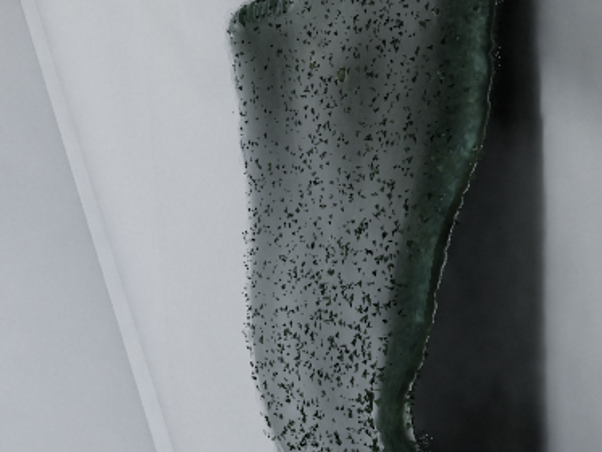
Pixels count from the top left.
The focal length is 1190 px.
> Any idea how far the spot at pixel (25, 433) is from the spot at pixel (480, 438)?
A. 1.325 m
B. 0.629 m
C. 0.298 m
C. 0.298 m
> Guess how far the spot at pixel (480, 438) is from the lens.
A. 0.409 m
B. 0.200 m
B. 0.200 m
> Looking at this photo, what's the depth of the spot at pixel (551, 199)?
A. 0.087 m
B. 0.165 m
B. 0.165 m
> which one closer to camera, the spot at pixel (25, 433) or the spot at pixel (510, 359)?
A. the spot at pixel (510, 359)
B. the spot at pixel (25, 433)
A. the spot at pixel (510, 359)
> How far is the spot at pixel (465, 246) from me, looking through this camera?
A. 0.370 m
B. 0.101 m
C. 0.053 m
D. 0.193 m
D. 0.193 m
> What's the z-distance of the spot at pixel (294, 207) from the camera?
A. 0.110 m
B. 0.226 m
B. 0.226 m
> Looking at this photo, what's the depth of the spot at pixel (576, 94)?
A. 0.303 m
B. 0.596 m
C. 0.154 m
C. 0.154 m
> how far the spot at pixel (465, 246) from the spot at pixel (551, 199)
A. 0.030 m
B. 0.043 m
A. 0.030 m
